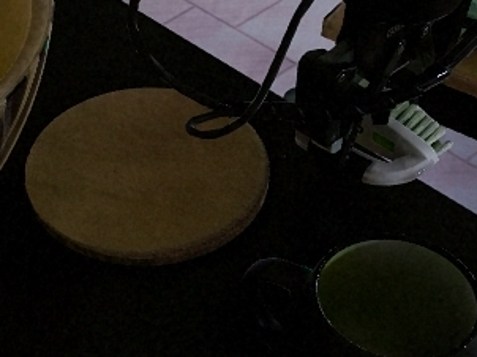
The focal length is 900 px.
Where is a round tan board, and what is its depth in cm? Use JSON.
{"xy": [182, 196], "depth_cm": 64.9}
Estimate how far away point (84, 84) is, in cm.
74.6
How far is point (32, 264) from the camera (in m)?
0.63
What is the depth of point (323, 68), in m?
0.52
